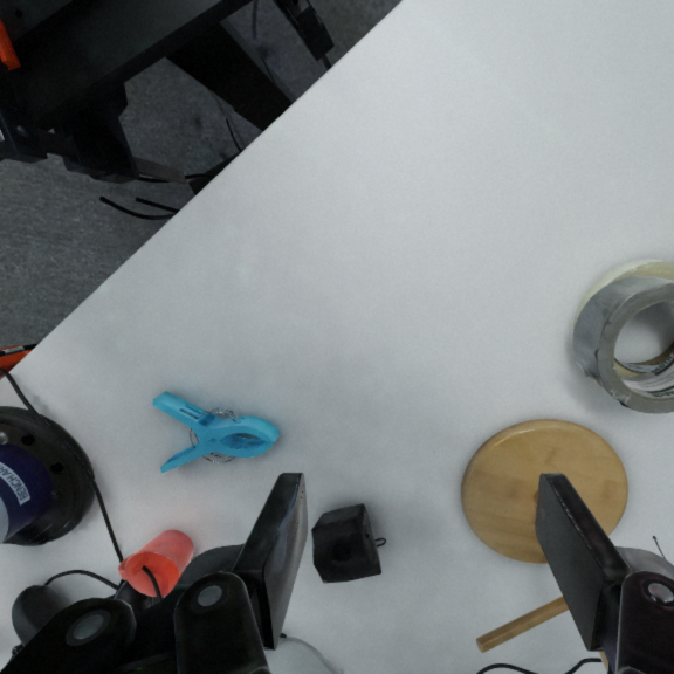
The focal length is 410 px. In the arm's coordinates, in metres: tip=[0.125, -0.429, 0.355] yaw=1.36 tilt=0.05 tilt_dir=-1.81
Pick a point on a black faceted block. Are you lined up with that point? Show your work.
Black faceted block: at (341, 558)
Where the gripper would land: (416, 317)
Offset right in the picture ~ -0.071 m
Offset up in the picture ~ -0.229 m
Picture right, in the arm's axes = (cos(yaw), sin(yaw)) = (cos(1.36), sin(1.36)) = (0.209, 0.978)
Picture up, in the arm's axes = (-sin(yaw), cos(yaw)) = (-0.978, 0.209)
Move = offset right * picture right + offset up * picture up = -0.071 * (0.209, 0.978) + (-0.229) * (-0.978, 0.209) = (0.209, -0.117) m
Goal = tip + move = (0.125, -0.429) + (0.209, -0.117) = (0.334, -0.546) m
Length of the move = sqrt(0.209**2 + (-0.117)**2) = 0.240 m
Lined up (within 0.02 m)? 0.240 >= 0.02, so no
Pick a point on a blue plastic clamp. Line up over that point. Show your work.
Blue plastic clamp: at (208, 435)
Where the gripper would land: (416, 317)
Offset right in the picture ~ -0.201 m
Offset up in the picture ~ -0.115 m
Picture right, in the arm's axes = (cos(yaw), sin(yaw)) = (cos(1.36), sin(1.36)) = (0.209, 0.978)
Picture up, in the arm's axes = (-sin(yaw), cos(yaw)) = (-0.978, 0.209)
Move = offset right * picture right + offset up * picture up = -0.201 * (0.209, 0.978) + (-0.115) * (-0.978, 0.209) = (0.070, -0.221) m
Goal = tip + move = (0.125, -0.429) + (0.070, -0.221) = (0.195, -0.650) m
Length of the move = sqrt(0.070**2 + (-0.221)**2) = 0.232 m
Lined up before moving (within 0.02 m)? 0.232 >= 0.02, so no
